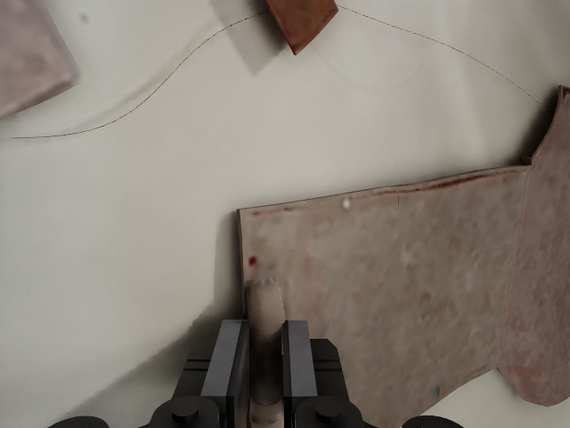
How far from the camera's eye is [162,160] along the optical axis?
4.78 inches

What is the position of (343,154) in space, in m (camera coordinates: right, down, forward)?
(0.018, -0.018, 0.151)

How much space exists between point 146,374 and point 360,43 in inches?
4.29

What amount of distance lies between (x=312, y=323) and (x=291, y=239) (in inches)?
1.13

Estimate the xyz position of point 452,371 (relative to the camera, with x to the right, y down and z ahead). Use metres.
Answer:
(0.066, 0.062, 0.199)

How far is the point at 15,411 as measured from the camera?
0.115m

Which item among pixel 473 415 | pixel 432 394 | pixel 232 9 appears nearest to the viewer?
pixel 232 9

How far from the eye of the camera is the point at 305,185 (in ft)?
0.479

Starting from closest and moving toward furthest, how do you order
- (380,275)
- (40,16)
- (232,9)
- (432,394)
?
1. (40,16)
2. (232,9)
3. (380,275)
4. (432,394)

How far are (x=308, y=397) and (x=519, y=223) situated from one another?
135 millimetres

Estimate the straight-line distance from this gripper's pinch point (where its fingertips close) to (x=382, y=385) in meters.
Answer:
0.063

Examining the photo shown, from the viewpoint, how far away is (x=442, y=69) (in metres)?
0.166

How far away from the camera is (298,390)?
100 millimetres

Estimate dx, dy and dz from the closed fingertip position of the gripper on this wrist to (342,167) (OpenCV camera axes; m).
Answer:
(0.022, -0.053, 0.022)

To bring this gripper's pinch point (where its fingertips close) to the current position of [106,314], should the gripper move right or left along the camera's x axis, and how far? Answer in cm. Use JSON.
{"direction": "left", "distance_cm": 3.8}

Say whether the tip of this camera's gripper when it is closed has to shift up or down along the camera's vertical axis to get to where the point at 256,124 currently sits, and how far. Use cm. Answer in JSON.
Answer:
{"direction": "up", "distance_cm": 6.3}

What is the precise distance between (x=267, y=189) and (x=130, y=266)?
4.2cm

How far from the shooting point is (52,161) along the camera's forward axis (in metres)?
0.108

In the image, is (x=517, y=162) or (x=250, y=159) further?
(x=517, y=162)

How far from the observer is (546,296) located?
223mm

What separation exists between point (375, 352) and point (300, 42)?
10.4cm

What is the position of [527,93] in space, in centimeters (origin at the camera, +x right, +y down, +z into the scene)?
(9.3, -4.6, 19.4)

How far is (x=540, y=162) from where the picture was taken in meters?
0.193

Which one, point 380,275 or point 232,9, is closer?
point 232,9

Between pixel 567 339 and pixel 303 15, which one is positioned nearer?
pixel 303 15

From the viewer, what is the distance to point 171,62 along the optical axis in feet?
0.387
